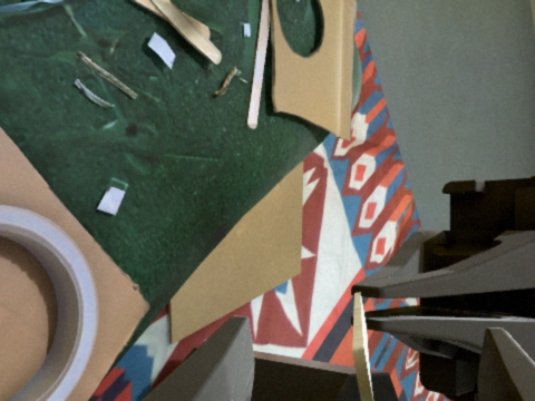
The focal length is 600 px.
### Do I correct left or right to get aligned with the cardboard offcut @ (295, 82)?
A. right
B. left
B. left

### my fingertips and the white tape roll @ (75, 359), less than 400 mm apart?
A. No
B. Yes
B. Yes

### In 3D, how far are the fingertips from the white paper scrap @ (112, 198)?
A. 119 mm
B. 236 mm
B. 236 mm

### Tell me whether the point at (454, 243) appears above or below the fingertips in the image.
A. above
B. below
A. above

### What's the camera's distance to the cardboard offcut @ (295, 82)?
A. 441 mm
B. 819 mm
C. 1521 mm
A. 441 mm

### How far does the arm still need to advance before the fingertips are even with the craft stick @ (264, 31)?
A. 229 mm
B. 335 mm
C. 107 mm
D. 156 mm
B. 335 mm

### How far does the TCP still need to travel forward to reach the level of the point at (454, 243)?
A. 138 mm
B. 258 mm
A. 138 mm

